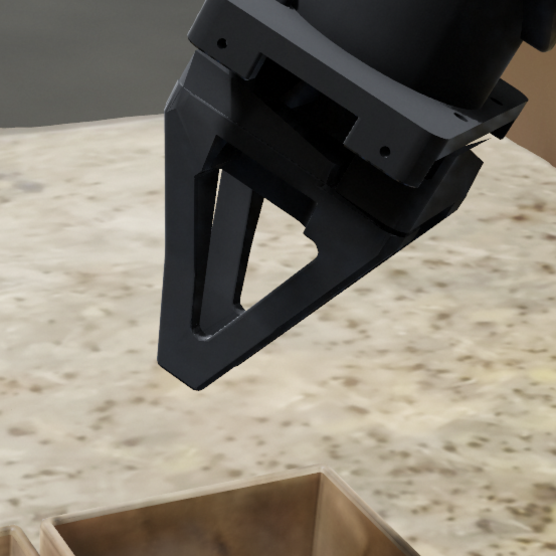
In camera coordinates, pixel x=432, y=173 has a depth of 0.375 metres.
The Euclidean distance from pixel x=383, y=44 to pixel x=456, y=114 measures 0.025 metres.
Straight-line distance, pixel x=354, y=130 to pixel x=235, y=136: 0.038 metres.
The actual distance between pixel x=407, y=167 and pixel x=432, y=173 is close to 0.018 metres.
